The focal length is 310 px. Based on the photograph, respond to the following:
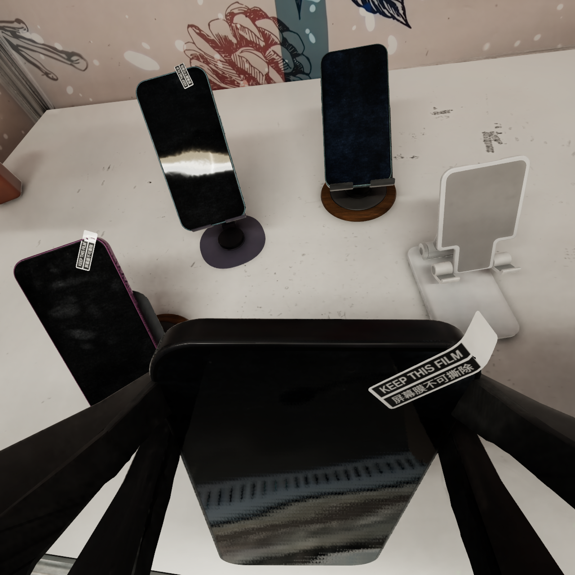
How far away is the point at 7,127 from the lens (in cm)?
64.9

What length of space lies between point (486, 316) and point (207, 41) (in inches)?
25.78

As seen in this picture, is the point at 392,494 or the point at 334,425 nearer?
the point at 334,425

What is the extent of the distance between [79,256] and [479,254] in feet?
1.087

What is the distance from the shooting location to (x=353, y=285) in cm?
34.4

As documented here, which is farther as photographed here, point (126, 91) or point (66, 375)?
point (126, 91)

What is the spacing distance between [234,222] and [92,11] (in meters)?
0.520

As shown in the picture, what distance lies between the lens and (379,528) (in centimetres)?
11.8

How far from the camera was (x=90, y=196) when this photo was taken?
49.1cm

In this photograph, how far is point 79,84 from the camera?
66.4 centimetres

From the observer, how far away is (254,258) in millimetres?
382

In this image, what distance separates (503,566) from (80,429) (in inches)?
3.33

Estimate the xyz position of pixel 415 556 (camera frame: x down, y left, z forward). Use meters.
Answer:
(0.191, -0.091, 0.224)

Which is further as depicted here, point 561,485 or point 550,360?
point 550,360

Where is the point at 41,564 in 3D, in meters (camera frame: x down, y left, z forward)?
(0.223, 0.198, 0.253)

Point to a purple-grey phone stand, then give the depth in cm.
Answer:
[242, 235], 39.3 cm

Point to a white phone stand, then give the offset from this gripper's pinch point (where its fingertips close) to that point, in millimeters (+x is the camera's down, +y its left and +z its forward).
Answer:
[455, 271], offset (-41, -146, 191)

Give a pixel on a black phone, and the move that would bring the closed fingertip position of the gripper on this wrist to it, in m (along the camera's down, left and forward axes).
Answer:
[289,431], offset (0.010, 0.005, -0.015)

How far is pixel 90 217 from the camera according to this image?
0.465 meters

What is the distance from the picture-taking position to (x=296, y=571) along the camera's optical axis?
0.229 metres
